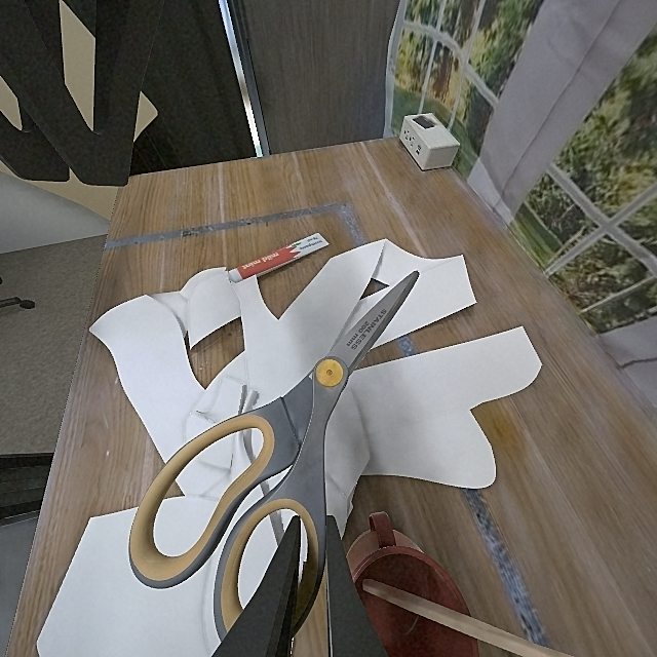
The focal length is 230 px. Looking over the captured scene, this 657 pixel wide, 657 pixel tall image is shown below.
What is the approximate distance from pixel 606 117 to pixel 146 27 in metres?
0.434

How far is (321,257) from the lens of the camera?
0.416m

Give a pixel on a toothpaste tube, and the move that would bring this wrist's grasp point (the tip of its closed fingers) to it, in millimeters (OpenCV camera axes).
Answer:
(269,266), offset (-92, -189, 286)

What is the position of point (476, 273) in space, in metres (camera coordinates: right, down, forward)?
(0.250, -0.093, 0.394)

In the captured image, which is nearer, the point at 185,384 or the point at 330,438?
the point at 330,438

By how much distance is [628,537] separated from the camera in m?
0.242

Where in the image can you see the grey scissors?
(305, 406)

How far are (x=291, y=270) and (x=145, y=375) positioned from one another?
0.261 metres

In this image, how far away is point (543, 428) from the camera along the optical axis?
0.945 ft

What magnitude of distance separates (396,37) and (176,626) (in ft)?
3.727

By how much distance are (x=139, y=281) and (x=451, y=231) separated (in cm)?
56.3

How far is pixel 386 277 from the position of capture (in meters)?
0.385

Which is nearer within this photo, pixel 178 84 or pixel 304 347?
pixel 304 347

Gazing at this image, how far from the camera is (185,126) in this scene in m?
1.380

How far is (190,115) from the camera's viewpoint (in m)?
1.315

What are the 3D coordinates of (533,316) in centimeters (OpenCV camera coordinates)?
(31.2, -1.8, 35.7)

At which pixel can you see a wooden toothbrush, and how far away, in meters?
(503, 642), 0.140 meters

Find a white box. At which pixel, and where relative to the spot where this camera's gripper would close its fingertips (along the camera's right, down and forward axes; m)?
(436, 140), offset (0.233, -0.481, 0.388)

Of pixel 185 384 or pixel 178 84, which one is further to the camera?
pixel 178 84

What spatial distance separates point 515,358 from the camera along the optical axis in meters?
0.318

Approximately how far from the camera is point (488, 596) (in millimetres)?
224
